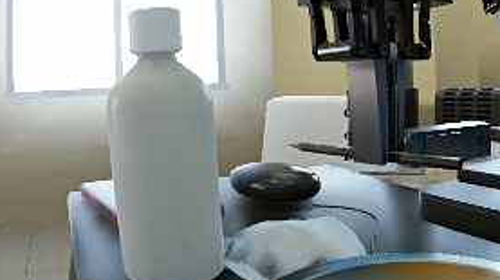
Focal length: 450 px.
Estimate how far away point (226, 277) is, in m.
0.241
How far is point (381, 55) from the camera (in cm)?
25.4
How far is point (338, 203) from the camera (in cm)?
39.2
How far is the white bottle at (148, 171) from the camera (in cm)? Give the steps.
Real size: about 5.6 cm
Edges: (112, 174), (217, 166)
Apparent size = sqrt((217 - 112)^2 + (174 - 166)^2) = 105 px
Depth = focal length * real size / apparent size = 450 * 5.6 / 105 = 24.0 cm
